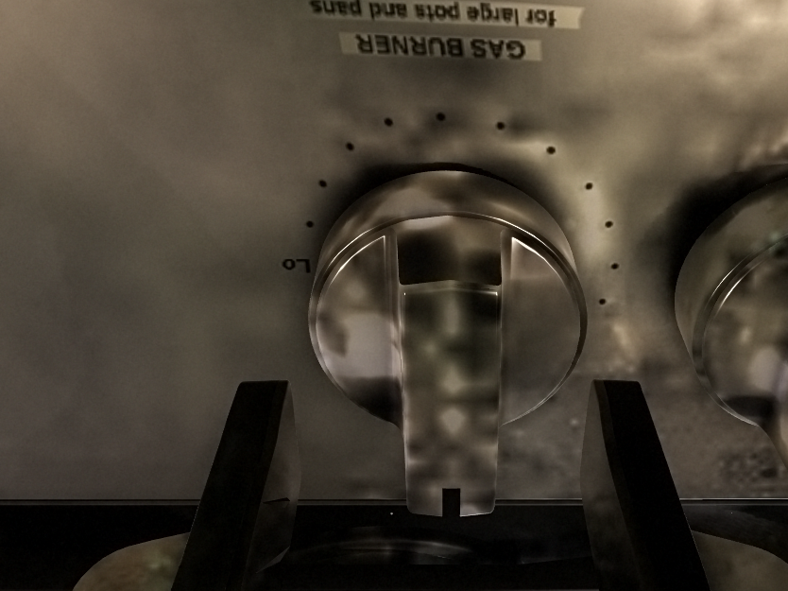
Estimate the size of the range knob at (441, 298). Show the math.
Actual span: about 5.1 cm
Endpoints: (374, 188), (515, 419)
Apparent span = sqrt((515 - 374)^2 + (419 - 188)^2) = 271 px
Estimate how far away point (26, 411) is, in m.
0.185
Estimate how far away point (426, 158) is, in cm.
15.4
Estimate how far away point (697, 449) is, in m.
0.191
